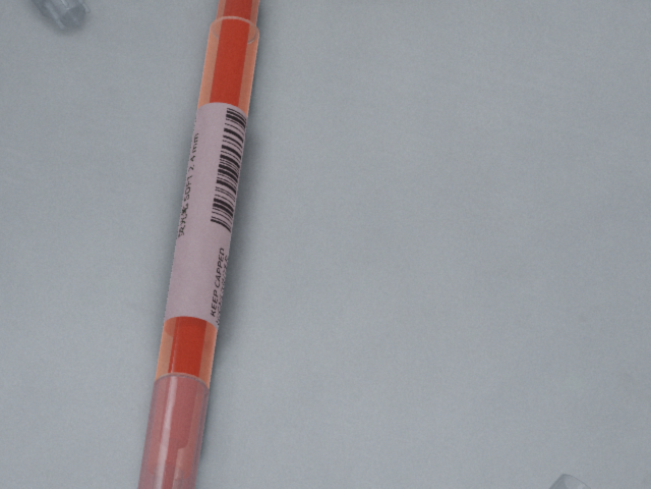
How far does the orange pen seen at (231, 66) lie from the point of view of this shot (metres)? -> 0.432 m
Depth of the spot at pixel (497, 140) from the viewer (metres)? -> 0.423 m
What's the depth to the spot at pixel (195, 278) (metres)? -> 0.408 m
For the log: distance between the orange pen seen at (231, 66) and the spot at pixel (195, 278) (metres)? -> 0.048 m
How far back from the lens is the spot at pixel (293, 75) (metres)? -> 0.441 m
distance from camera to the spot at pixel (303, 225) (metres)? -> 0.422 m
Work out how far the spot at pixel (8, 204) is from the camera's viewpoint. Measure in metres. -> 0.438 m
